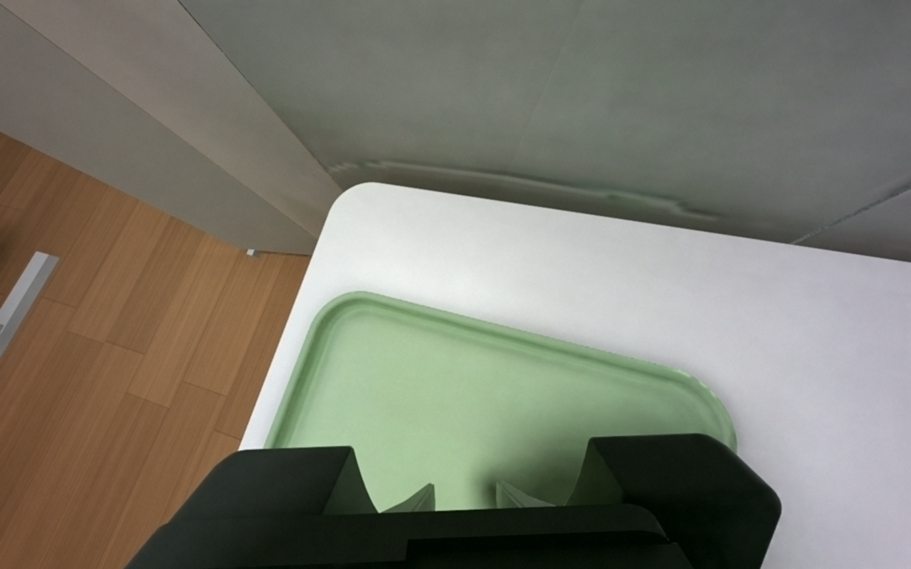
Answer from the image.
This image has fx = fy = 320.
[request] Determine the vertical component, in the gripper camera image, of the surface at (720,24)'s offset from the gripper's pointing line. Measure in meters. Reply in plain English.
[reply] Seen from the wrist camera, the surface at (720,24) sits off the gripper axis vertically, at 0.191 m up.
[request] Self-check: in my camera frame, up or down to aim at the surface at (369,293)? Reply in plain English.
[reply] The gripper, to aim squarely at the surface at (369,293), must move in the image up.
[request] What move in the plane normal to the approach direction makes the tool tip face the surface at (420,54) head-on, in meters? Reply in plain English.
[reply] To point right at the surface at (420,54), I need to shift 0.022 m left and 0.198 m up.
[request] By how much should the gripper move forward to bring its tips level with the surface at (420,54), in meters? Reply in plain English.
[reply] Counting only the direction the gripper points, the surface at (420,54) is ahead of the jaw tips by 0.097 m.
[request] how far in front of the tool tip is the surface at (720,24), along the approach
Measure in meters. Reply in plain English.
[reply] The forward distance from the fingertips along the approach axis to the surface at (720,24) is 0.044 m.
